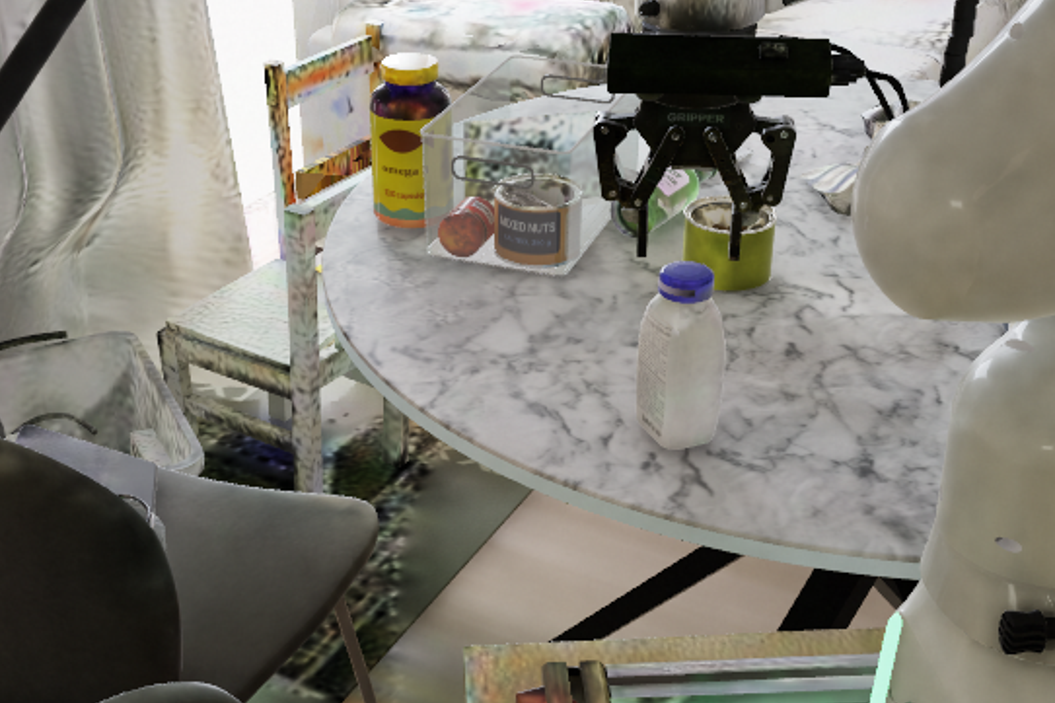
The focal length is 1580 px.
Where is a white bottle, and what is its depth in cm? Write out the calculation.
Pixel: (680, 370)
Edges: (676, 449), (683, 303)
Size in the image = sqrt((683 - 676)**2 + (449 - 303)**2) = 146 px
Physical size ~ 11.5 cm
Distance = focal length * physical size / size in the image = 1580 * 11.5 / 146 = 124.5 cm
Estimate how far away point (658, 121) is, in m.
1.09
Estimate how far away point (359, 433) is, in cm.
265.0
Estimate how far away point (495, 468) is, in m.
1.21
